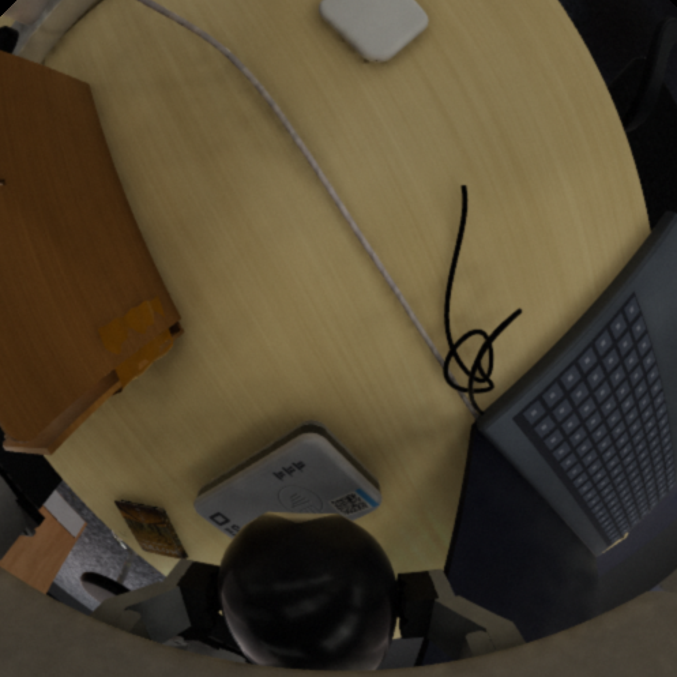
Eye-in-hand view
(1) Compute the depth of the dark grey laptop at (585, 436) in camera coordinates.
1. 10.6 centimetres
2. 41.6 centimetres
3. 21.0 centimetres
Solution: 3
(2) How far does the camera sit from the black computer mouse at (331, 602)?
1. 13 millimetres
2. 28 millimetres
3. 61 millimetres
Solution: 3
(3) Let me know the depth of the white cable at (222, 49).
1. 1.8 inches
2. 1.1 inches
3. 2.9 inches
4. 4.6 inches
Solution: 4
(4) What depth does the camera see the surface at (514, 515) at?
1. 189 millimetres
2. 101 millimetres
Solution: 1
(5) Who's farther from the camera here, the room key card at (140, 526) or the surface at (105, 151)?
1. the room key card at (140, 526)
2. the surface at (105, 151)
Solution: 1
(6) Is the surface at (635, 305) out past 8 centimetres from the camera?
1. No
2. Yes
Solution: 2
